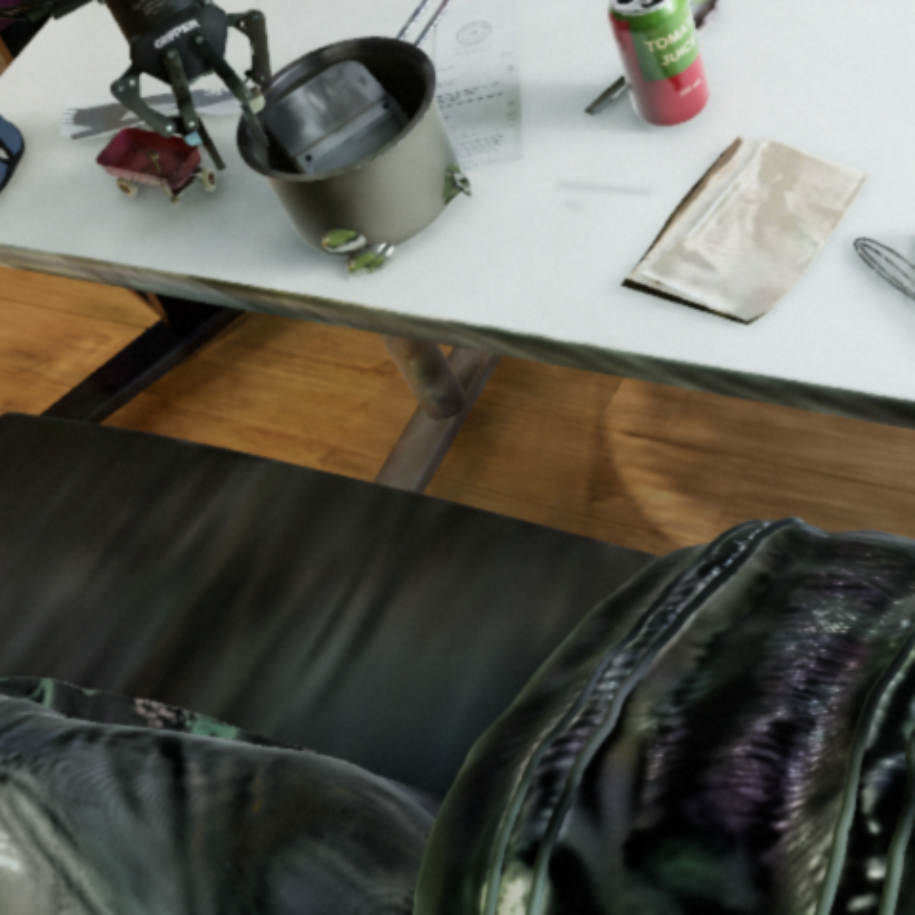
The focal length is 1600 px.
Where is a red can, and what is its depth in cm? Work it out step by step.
Location: (640, 10)
Opposite edges: (619, 56), (696, 37)
Apparent size = sqrt((696 - 619)^2 + (56 - 37)^2) = 79 px
Real size ≈ 6.4 cm
Distance = focal length * real size / apparent size = 1600 * 6.4 / 79 = 129.6 cm
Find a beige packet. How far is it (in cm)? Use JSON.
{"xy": [745, 207], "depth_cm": 123.9}
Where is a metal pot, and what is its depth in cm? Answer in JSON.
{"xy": [400, 201], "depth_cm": 130.6}
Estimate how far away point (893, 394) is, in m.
1.099
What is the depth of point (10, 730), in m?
1.165
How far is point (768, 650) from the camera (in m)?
0.893
